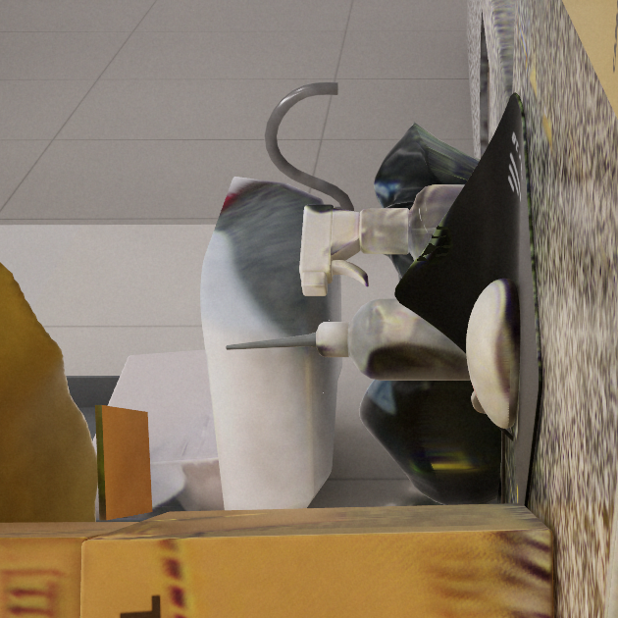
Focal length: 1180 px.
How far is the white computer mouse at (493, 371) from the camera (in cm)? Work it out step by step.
Real size ≈ 8.6 cm
Edges: (493, 281), (493, 421)
Size in pixels = 421 - 281 = 140 px
Distance from the camera = focal length × real size / size in pixels = 1180 × 8.6 / 140 = 72.5 cm
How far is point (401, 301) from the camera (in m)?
0.78
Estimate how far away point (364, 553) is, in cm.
50.6
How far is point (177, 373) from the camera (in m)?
1.31
